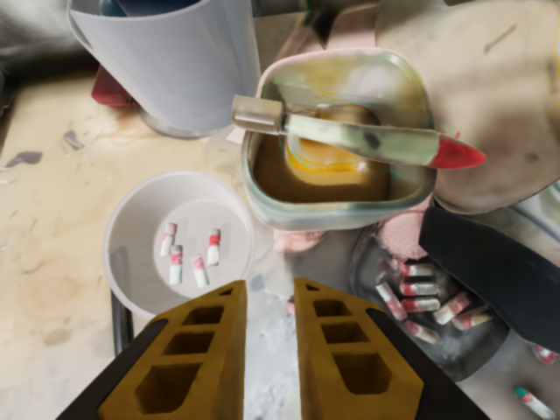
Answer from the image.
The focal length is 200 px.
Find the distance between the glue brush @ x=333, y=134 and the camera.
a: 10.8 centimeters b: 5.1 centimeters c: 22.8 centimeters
a: 10.8 centimeters
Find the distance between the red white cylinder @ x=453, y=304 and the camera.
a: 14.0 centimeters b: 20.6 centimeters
a: 14.0 centimeters
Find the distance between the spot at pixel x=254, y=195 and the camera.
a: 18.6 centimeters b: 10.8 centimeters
b: 10.8 centimeters
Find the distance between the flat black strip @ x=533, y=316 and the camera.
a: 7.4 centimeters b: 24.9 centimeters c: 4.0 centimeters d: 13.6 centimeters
d: 13.6 centimeters
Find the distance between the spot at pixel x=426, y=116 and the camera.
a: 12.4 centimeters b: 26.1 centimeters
a: 12.4 centimeters
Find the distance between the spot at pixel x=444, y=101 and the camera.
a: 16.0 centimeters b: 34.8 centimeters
a: 16.0 centimeters
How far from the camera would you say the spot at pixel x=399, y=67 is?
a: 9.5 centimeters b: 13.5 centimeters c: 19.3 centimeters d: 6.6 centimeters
b: 13.5 centimeters
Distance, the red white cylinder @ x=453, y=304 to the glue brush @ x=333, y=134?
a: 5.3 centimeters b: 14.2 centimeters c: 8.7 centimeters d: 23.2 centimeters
b: 14.2 centimeters
